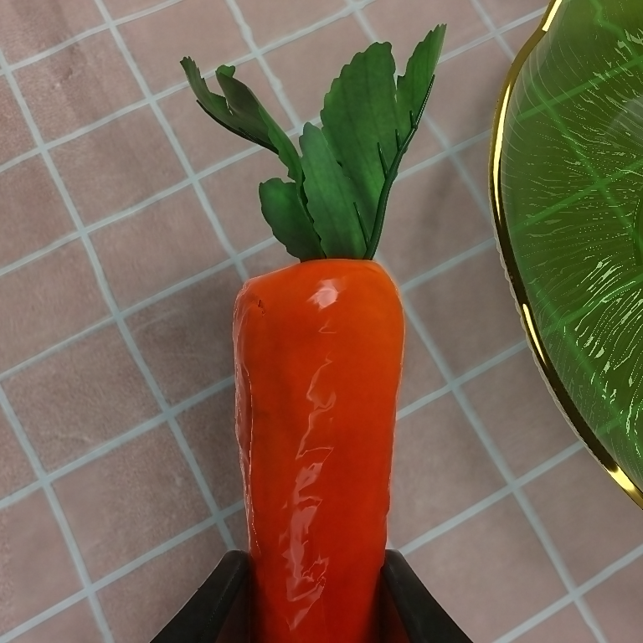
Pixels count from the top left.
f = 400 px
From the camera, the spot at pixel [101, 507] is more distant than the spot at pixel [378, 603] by 6.0 cm.
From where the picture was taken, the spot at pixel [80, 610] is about 13.3 cm away.
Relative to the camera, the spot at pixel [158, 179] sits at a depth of 15.8 cm.
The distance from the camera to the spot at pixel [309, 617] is 7.1 cm.
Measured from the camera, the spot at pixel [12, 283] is 15.1 cm away.
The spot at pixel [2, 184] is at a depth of 15.7 cm.
